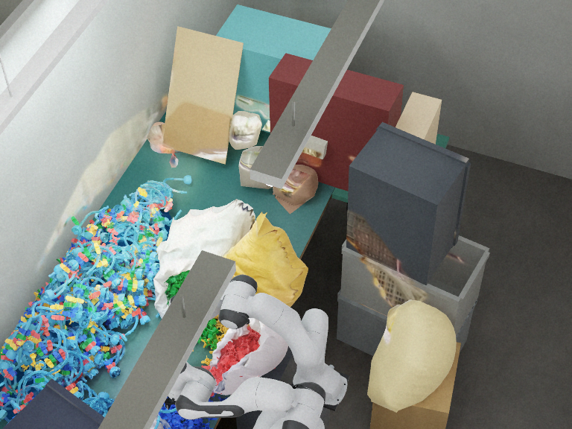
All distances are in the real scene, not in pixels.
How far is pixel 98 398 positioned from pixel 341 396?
0.997 metres

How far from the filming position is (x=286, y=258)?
4608 millimetres

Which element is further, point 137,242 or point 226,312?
point 137,242

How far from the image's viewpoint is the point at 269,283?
459.4 centimetres

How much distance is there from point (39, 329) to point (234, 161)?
4.669ft

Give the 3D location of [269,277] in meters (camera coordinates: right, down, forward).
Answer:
(-0.071, 0.277, 4.594)

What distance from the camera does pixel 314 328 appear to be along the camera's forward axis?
403.2 centimetres

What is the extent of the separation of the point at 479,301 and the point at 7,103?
3.016m

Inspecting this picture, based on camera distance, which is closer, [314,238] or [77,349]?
[77,349]

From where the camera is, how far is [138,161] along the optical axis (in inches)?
211.55

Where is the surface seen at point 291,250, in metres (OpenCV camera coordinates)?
(0.025, 0.162, 4.662)

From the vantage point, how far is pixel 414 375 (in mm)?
4705

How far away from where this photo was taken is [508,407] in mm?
5286

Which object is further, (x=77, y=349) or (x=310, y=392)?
(x=77, y=349)

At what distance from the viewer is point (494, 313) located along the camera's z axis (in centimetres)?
564.9

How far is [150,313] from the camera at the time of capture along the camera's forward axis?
4.777 meters

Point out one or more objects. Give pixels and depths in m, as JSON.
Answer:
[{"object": "filled sack", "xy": [406, 355], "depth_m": 4.701}]

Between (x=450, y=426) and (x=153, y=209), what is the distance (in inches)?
72.21
